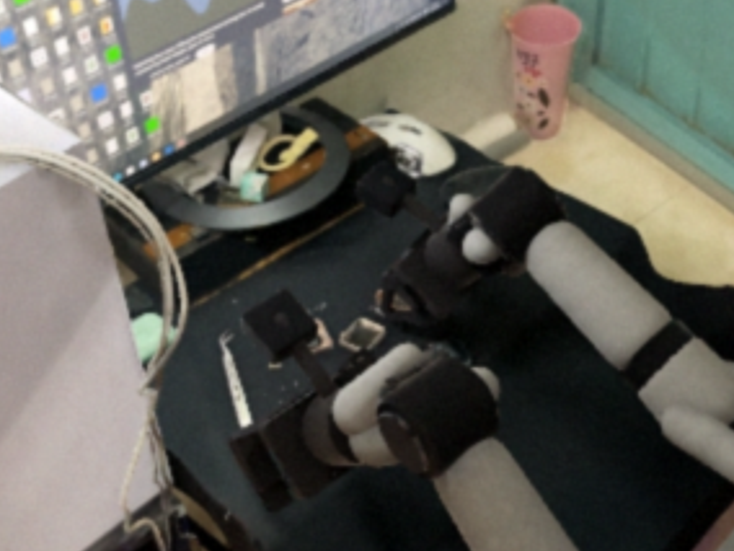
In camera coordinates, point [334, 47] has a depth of 134 centimetres.
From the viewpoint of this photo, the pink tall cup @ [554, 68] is 178 centimetres away.
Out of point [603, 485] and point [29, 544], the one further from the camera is point [603, 485].
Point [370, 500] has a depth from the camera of 116 centimetres.
